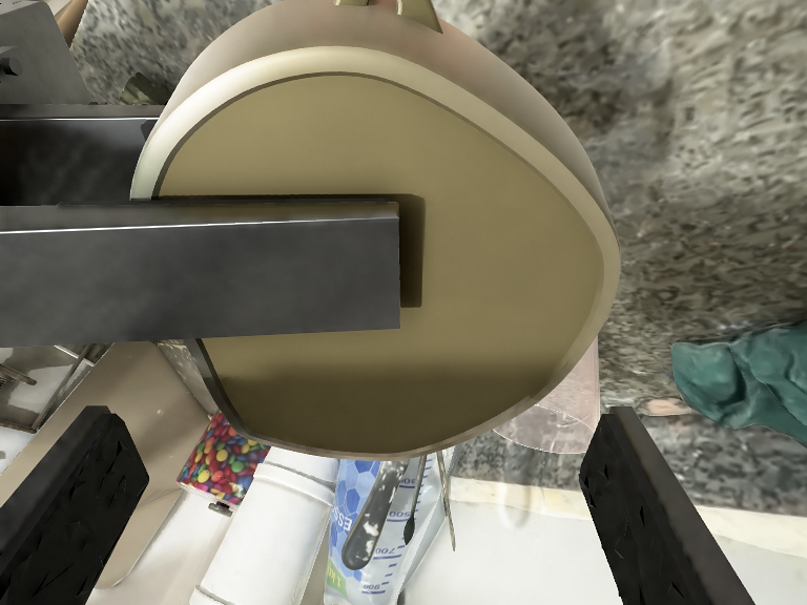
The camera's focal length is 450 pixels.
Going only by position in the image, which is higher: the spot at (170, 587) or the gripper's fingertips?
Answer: The gripper's fingertips.
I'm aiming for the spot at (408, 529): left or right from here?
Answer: Right.
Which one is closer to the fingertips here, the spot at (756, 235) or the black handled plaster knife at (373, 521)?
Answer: The spot at (756, 235).
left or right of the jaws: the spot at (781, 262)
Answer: Right.
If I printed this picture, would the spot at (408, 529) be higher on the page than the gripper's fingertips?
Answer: No.
